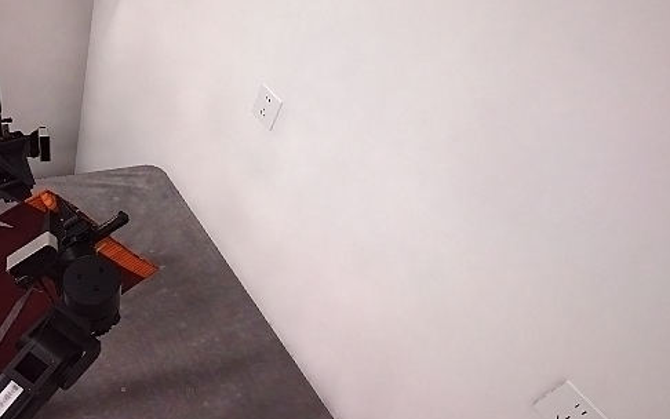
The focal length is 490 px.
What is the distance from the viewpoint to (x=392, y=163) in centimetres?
99.6

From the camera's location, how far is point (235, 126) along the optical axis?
131.8cm

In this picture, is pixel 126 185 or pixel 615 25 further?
pixel 126 185

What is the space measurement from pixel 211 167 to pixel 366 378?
732mm

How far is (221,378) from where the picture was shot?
1179mm

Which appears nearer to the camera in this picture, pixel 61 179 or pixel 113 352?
pixel 113 352

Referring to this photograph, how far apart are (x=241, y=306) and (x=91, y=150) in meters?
1.223

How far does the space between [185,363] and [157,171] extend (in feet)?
2.375

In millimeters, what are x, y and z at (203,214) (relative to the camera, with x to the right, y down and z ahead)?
(-425, 15, 1519)

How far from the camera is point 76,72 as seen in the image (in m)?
1.925

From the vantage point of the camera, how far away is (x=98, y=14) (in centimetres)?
176.7

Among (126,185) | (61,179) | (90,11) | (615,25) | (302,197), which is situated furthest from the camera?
(90,11)

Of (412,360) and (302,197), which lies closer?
(412,360)

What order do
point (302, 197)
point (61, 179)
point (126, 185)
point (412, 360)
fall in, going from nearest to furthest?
point (412, 360) → point (302, 197) → point (61, 179) → point (126, 185)

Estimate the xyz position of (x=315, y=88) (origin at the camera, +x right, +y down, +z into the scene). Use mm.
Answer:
(-49, -271, 1093)

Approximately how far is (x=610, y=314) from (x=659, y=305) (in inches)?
2.54

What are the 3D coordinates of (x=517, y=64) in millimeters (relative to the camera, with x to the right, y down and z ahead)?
(277, -227, 803)

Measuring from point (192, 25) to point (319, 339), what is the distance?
948mm

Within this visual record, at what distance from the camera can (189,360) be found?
3.852 ft

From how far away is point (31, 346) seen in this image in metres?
0.494

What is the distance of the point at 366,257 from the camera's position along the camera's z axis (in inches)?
43.00

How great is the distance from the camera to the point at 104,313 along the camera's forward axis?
0.517 metres

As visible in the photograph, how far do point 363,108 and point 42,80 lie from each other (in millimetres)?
1541
